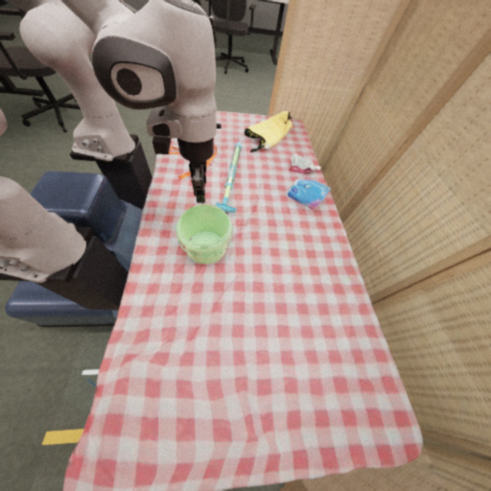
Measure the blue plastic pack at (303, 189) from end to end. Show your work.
Physical span ≈ 12.5 cm
Endpoints: (293, 183), (323, 200)
Apparent span = √((323 - 293)² + (200 - 183)²) = 34 px
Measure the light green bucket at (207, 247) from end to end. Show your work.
Physical span ≈ 16.5 cm
Endpoints: (184, 212), (225, 252)
Apparent span = √((225 - 184)² + (252 - 212)²) = 57 px
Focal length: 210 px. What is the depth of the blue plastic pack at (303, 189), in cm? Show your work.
Distance = focal length · physical span / apparent span = 210 · 12.5 / 34 = 77.2 cm
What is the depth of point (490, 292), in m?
0.56
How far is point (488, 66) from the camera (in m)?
0.56
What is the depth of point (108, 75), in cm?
28.7
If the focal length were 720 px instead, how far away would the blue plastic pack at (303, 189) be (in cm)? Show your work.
Distance = focal length · physical span / apparent span = 720 · 12.5 / 34 = 264.7 cm
